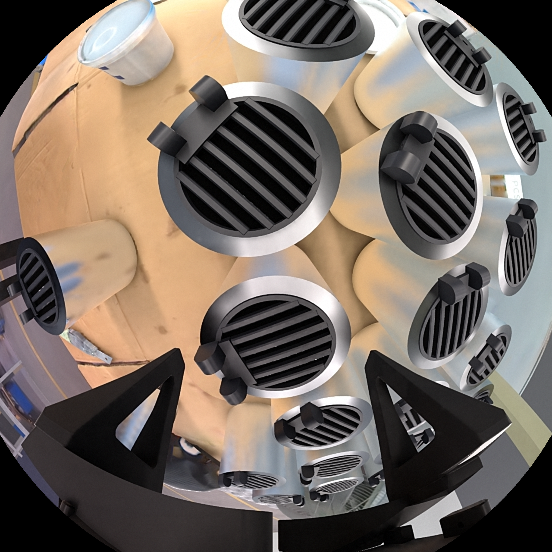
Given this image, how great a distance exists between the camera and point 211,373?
98 mm

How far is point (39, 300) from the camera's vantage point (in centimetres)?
10.4

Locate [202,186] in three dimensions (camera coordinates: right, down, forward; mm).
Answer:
(-33, -40, 88)

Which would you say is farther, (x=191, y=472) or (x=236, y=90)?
(x=191, y=472)

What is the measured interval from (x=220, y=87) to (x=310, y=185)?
5.7 cm

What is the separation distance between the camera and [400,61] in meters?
0.077

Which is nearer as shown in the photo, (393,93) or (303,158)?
(303,158)

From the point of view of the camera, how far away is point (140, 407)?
0.693 feet

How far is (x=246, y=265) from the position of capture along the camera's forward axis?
13.0 cm

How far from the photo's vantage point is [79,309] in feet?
0.403

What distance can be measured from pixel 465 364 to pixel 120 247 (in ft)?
1.130

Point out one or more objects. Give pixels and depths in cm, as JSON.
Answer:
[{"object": "white paste tub", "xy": [155, 59], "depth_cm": 11.5}, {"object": "silver cylinder", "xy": [259, 352], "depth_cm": 11.6}]

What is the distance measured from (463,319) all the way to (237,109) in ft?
0.617

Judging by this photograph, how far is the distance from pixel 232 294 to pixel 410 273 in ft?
0.377

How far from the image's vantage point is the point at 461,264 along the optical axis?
0.333 feet

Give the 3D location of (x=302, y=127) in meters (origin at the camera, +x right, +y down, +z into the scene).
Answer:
(0.011, -0.065, 0.080)

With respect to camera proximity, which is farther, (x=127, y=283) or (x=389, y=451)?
(x=127, y=283)

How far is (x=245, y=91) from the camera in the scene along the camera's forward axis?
7.3 cm
